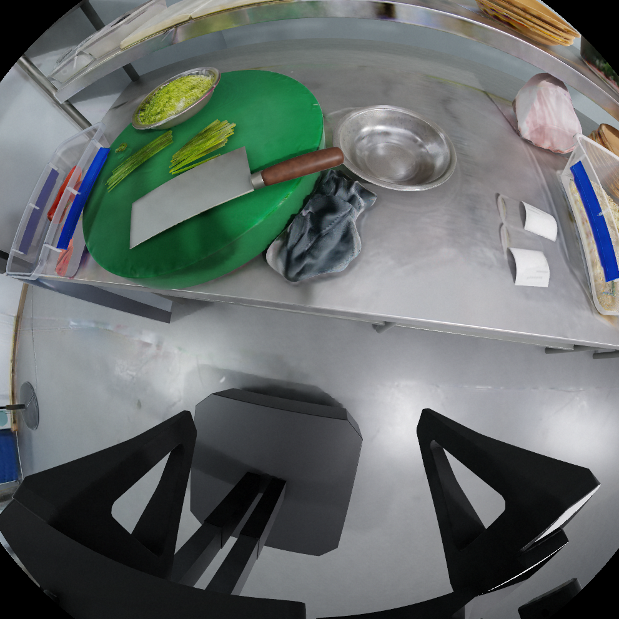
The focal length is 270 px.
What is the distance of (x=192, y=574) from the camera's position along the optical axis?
0.986ft

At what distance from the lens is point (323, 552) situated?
28.30 inches

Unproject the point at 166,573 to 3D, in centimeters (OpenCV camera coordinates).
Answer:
(-5.2, 9.5, 5.2)

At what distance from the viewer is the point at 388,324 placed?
0.847m

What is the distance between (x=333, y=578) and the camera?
0.877 m

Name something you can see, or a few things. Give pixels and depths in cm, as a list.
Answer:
- dark grey cloth (305, 245): 33.5 cm
- silver cleaver (207, 178): 31.1 cm
- empty steel bowl (369, 135): 37.8 cm

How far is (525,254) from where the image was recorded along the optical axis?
0.316 metres

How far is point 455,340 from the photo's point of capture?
3.459 feet

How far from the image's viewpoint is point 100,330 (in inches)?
49.52

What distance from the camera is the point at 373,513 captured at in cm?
94.4

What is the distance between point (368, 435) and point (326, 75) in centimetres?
122.7

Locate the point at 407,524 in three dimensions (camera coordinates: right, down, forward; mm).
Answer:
(461, 1016, 910)

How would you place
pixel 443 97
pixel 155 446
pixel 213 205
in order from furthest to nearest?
pixel 443 97, pixel 213 205, pixel 155 446

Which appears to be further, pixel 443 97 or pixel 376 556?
pixel 376 556

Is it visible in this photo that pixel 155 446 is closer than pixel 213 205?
Yes

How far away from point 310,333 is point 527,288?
88.9cm

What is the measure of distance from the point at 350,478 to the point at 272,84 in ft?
3.554

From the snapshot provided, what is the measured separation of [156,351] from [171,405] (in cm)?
27.8
